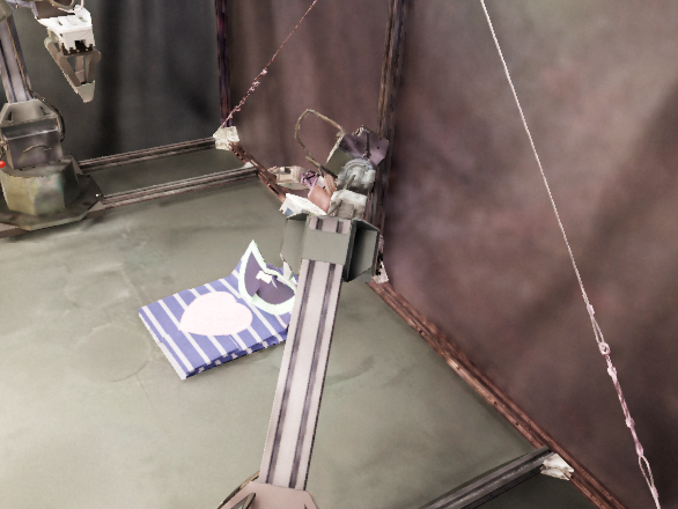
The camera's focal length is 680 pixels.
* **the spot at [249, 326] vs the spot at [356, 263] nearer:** The spot at [356, 263].
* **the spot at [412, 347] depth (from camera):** 103 centimetres.
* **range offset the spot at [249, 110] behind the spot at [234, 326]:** 45 centimetres.
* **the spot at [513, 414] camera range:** 91 centimetres.
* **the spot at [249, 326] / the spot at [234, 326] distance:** 2 centimetres.
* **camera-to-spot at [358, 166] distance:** 88 centimetres.
